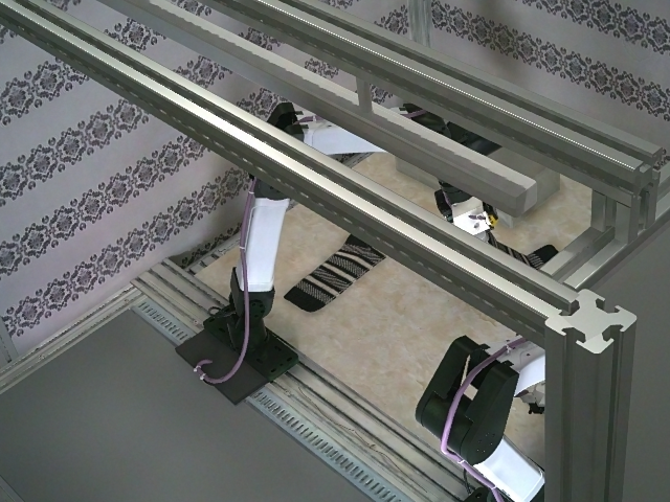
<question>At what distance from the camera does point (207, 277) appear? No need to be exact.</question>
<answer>2.1 meters.</answer>
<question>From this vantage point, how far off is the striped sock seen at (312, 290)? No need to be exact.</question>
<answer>2.1 meters.</answer>
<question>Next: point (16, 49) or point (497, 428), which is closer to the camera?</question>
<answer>Point (497, 428).</answer>
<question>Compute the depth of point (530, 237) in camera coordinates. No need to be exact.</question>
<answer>2.1 meters.</answer>
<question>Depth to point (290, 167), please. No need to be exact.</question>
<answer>0.8 meters.</answer>
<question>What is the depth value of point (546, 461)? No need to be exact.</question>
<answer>0.7 meters.</answer>
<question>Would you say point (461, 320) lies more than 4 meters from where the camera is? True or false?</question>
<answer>False.</answer>
